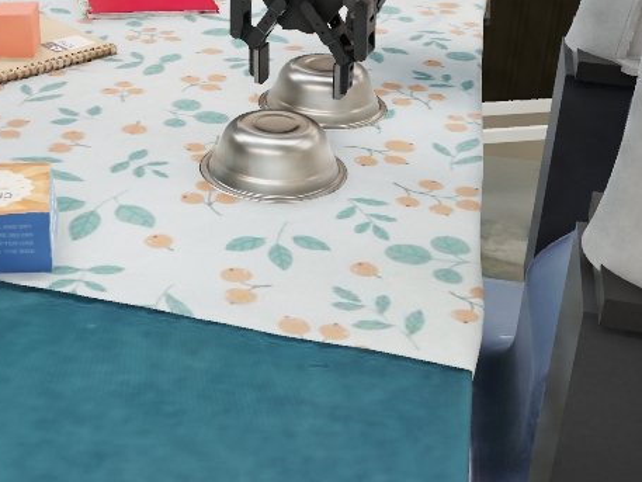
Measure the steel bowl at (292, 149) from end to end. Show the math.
Real size ≈ 12.1 cm
Edge pixels: (210, 150), (342, 162)
Size in the image = √((342 - 210)² + (162 - 150)²) = 133 px
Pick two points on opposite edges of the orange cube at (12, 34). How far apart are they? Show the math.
Real size ≈ 6.5 cm
Edge pixels: (12, 1), (12, 57)
Size in the image = 57 - 1 = 56 px
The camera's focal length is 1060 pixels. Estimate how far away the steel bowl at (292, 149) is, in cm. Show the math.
Distance from the camera = focal length × real size / size in the image = 1060 × 12.1 / 133 = 96.4 cm
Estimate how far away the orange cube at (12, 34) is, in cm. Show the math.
Distance from the camera = focal length × real size / size in the image = 1060 × 6.5 / 56 = 123.0 cm
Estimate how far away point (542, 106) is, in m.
2.435
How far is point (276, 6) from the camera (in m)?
0.974
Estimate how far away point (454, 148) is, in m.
1.004
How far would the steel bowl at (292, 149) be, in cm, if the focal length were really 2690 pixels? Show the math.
Distance from the camera = focal length × real size / size in the image = 2690 × 12.1 / 133 = 244.7 cm
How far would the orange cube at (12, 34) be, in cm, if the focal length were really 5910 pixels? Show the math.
Distance from the camera = focal length × real size / size in the image = 5910 × 6.5 / 56 = 686.0 cm
